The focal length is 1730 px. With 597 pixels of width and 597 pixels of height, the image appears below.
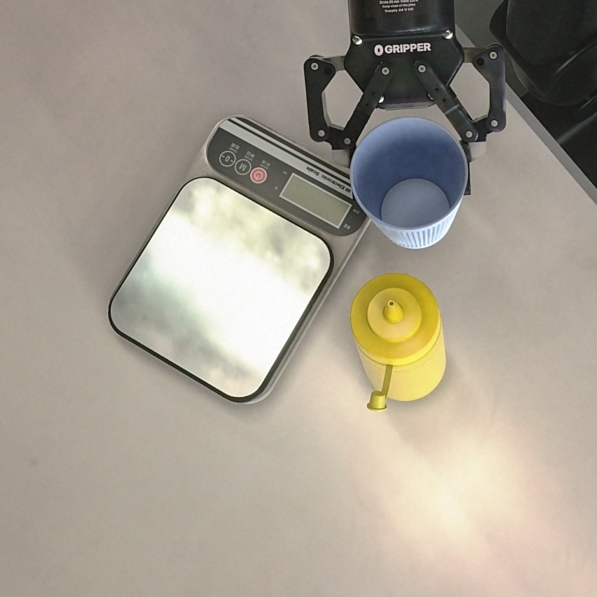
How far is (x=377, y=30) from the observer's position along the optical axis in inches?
46.54

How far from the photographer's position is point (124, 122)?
1.407 meters

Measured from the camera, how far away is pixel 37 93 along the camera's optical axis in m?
1.421

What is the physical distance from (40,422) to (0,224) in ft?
0.548

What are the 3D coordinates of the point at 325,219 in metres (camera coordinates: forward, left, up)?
(1.339, -0.021, 0.061)

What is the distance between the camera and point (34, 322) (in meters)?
1.377

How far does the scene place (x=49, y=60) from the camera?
142.6 cm

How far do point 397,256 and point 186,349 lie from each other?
0.601 ft

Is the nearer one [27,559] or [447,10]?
[447,10]

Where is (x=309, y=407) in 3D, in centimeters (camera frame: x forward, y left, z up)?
(133.8, -0.8, -8.5)

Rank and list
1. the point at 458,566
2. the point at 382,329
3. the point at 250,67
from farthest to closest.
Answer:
the point at 250,67, the point at 458,566, the point at 382,329

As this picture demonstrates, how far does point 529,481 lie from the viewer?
51.49 inches

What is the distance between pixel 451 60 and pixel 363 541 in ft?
1.216

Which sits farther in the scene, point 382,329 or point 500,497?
point 500,497

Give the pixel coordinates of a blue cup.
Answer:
(429,180)

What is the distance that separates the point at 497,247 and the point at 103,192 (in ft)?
1.048

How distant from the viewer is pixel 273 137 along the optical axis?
1358 millimetres

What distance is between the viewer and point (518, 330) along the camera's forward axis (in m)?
1.335
